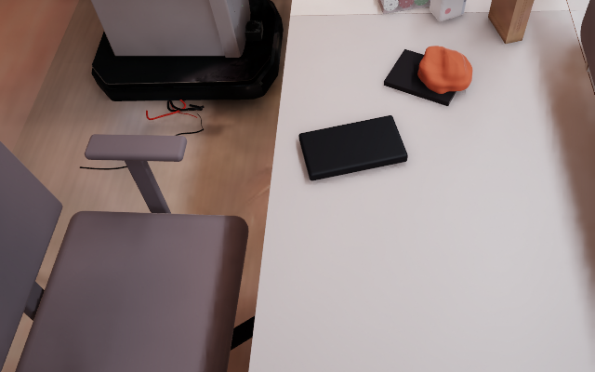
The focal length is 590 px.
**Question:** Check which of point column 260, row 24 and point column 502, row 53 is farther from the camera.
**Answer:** Point column 260, row 24.

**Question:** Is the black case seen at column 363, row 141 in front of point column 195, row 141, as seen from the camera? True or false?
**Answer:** True.

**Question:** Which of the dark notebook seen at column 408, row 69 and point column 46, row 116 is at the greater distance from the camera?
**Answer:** Point column 46, row 116.

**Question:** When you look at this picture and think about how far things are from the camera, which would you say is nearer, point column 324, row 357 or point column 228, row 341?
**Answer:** Point column 324, row 357.

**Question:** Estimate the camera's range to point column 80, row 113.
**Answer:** About 2.45 meters.

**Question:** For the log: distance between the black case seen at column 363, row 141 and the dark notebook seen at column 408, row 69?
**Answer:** About 0.25 meters.

